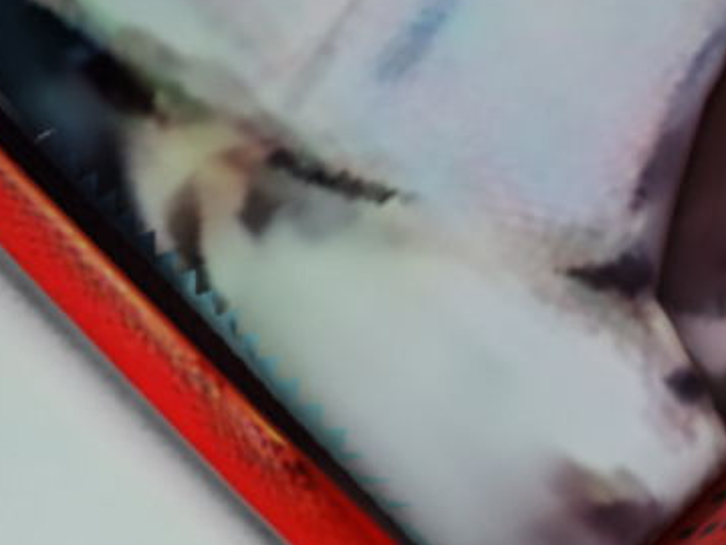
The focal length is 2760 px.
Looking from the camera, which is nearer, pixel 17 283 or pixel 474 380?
pixel 17 283

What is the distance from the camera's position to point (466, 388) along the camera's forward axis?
2.656 ft

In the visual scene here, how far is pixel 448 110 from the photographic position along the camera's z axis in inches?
33.58

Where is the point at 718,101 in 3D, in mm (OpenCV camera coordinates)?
(113, -54, 875)

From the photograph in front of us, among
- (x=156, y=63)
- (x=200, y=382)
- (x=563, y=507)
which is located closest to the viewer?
(x=200, y=382)

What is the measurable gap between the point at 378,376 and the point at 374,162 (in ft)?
0.23

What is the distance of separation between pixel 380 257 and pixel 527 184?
5.2 cm

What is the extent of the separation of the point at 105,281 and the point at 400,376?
0.342 ft

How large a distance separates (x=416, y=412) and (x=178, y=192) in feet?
0.33

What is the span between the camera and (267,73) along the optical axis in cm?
85.6

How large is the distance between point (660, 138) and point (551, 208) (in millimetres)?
43

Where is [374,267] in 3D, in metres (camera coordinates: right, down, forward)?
(0.003, -0.002, 0.821)

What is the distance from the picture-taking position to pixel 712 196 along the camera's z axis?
2.815ft

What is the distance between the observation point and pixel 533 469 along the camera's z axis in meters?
0.80

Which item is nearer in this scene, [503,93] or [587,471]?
[587,471]

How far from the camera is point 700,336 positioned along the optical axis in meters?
0.83

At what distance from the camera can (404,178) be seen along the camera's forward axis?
2.750 feet

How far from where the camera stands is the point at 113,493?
0.74 meters

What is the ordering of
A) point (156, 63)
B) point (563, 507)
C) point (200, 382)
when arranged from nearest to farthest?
point (200, 382), point (563, 507), point (156, 63)

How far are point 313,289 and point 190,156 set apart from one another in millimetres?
60

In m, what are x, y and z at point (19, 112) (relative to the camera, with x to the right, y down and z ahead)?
(-0.106, -0.049, 0.850)

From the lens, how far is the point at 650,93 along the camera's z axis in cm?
85.4
